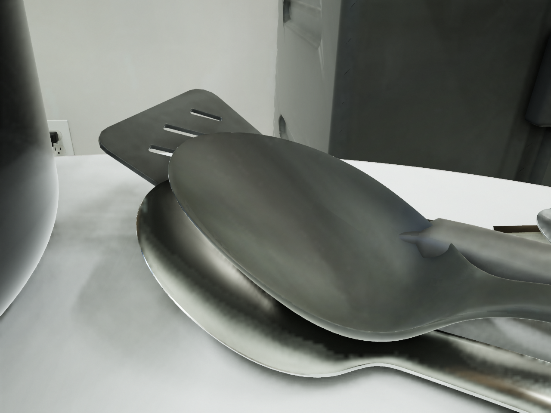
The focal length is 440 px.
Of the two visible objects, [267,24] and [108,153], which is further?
[267,24]

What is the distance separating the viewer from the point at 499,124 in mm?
508

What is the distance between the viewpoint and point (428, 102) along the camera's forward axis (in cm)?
48.8

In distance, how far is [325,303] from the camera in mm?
147

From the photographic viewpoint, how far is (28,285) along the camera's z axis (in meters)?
0.167

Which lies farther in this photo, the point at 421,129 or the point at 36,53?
the point at 36,53

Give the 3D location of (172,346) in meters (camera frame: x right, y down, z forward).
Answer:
(-0.033, 0.044, 0.141)

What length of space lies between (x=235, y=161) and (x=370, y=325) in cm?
8.0

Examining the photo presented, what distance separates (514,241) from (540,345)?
0.114 ft

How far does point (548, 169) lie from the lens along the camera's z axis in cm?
52.8

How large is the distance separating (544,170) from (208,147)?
1.640 ft

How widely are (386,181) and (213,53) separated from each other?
0.901 m

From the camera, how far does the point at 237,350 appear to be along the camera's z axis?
0.121 metres

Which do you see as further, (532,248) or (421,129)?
(421,129)

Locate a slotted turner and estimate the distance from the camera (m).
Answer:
(138, 132), 0.192 m

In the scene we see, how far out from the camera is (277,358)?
0.129 m

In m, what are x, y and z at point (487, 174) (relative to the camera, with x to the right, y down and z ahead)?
(0.258, -0.038, 0.538)

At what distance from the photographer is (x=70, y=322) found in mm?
149
